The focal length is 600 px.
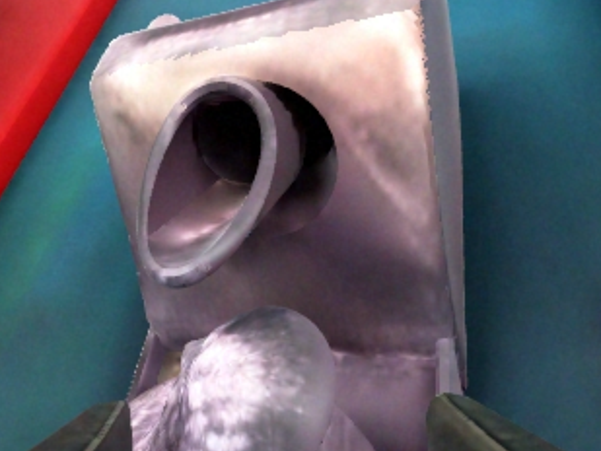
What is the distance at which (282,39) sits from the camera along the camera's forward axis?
105mm

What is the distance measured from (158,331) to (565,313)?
3.35 inches

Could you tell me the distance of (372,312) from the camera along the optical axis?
11.5 centimetres

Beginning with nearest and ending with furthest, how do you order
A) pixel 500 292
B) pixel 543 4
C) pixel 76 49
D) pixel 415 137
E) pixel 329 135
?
pixel 415 137 < pixel 500 292 < pixel 329 135 < pixel 543 4 < pixel 76 49

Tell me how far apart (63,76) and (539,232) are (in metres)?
0.202

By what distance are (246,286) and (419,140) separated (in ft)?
0.148

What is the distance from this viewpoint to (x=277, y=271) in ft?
0.389

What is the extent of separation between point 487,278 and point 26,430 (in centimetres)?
11.8

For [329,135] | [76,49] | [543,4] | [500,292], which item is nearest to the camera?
[500,292]

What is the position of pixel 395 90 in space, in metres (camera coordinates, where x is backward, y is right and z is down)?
(-0.102, 0.016, -0.023)

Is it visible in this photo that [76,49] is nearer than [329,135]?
No

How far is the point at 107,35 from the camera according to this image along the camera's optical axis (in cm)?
27.3

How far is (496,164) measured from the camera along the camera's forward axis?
0.519 feet

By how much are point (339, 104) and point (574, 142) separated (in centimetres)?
7.9

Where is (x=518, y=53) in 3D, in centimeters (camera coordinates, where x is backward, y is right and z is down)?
(-18.1, 6.4, -5.1)

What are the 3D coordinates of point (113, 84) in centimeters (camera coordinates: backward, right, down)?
(-11.6, -3.8, -2.9)

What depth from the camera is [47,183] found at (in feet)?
0.695

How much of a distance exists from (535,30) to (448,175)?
90 millimetres

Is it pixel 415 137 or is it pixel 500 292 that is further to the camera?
pixel 500 292

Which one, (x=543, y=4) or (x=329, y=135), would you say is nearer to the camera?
(x=329, y=135)

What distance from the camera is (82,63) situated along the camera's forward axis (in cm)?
26.3

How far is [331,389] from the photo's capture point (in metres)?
0.076

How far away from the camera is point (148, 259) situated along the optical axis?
0.296 feet
